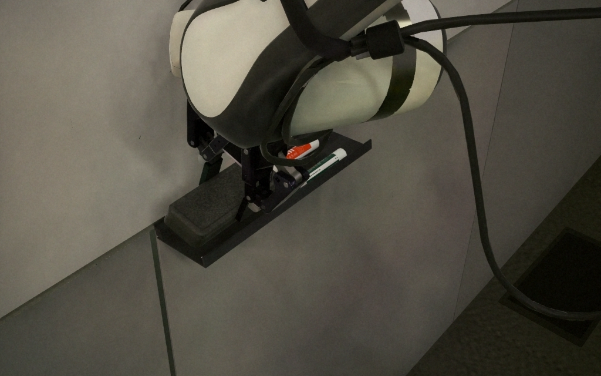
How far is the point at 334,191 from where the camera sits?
106.5 centimetres

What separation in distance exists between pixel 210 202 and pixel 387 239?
655mm

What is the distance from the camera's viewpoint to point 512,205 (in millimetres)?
1881

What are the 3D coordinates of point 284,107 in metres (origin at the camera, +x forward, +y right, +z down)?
(0.388, -0.009, -0.045)

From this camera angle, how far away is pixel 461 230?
1.62m

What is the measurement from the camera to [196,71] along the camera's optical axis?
415 millimetres

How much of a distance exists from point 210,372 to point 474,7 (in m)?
0.74

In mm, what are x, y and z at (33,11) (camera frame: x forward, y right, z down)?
(550, -211, -139)

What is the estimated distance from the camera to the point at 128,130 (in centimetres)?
68.0

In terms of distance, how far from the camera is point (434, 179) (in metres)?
1.36

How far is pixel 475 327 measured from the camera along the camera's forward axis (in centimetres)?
186.0

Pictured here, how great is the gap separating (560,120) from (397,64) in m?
1.62

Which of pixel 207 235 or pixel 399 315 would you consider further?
pixel 399 315

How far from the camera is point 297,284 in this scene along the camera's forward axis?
1.09 meters

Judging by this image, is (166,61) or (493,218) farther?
(493,218)

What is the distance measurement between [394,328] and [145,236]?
2.910 feet

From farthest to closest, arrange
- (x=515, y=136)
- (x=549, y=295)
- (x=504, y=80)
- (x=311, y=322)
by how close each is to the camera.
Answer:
(x=549, y=295), (x=515, y=136), (x=504, y=80), (x=311, y=322)
